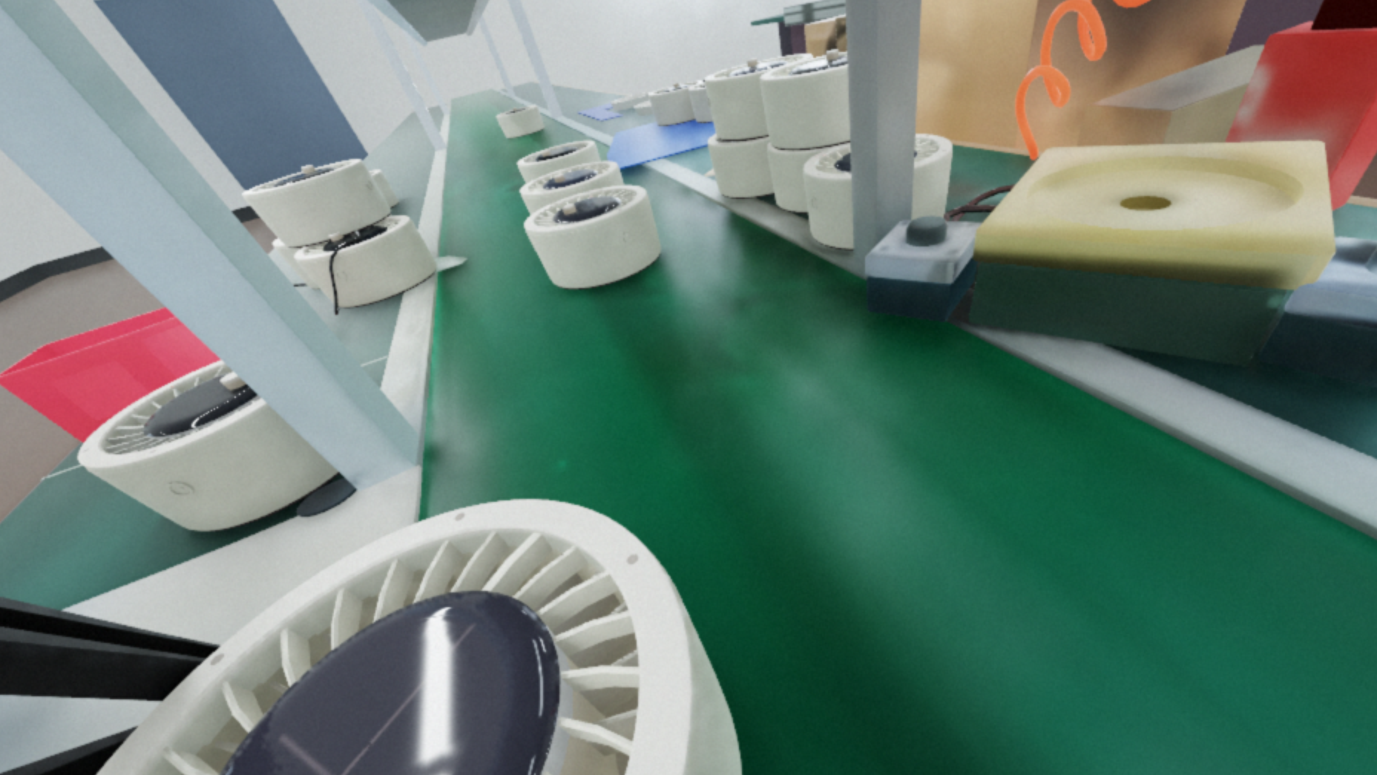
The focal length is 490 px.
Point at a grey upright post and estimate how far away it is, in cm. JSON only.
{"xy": [244, 308], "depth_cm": 26.2}
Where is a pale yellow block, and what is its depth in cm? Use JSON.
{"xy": [1080, 254], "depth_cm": 29.8}
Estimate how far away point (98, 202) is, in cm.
22.0
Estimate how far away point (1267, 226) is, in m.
0.267
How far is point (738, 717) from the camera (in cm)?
19.5
